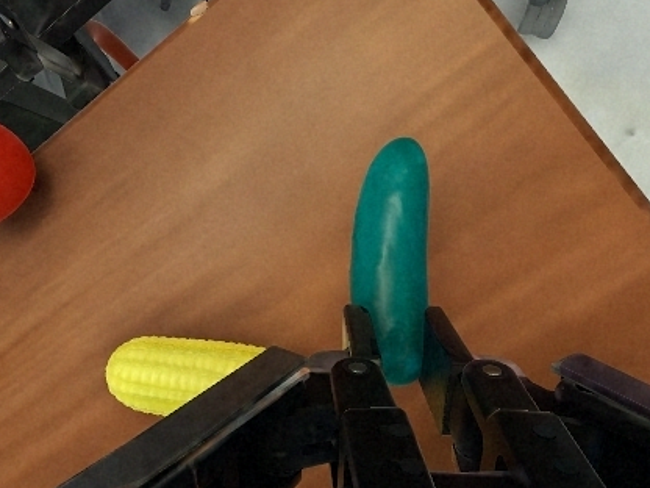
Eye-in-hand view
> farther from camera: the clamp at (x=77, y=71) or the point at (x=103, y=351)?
clamp at (x=77, y=71)
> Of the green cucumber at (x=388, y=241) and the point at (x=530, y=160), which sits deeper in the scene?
point at (x=530, y=160)
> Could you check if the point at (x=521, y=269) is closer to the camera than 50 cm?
Yes.
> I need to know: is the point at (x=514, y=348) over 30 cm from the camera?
No.
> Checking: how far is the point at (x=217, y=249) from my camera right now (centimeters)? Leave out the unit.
23.1
